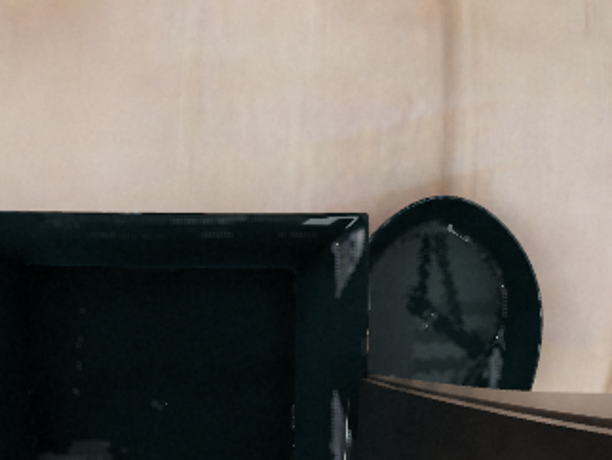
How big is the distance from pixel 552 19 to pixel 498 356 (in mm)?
84

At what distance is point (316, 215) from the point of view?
8.2 centimetres

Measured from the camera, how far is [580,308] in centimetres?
14.4

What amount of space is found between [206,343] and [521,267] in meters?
0.077

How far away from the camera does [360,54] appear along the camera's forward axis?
0.131 metres

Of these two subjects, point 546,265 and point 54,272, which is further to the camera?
point 546,265

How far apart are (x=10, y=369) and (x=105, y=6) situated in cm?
8.4

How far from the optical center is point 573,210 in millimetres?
141

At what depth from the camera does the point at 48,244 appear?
8.0cm

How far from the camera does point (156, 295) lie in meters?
0.092

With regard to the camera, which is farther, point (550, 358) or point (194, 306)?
point (550, 358)

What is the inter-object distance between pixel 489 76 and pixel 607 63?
0.120 feet

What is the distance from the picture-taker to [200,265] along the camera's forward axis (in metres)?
0.089

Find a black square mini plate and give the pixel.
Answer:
[97, 453]

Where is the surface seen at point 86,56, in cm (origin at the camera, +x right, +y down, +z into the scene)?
(-5.0, -3.9, 12.3)

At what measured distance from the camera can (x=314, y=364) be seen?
3.50 inches

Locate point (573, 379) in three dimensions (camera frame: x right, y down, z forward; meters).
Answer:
(0.072, 0.041, 0.146)
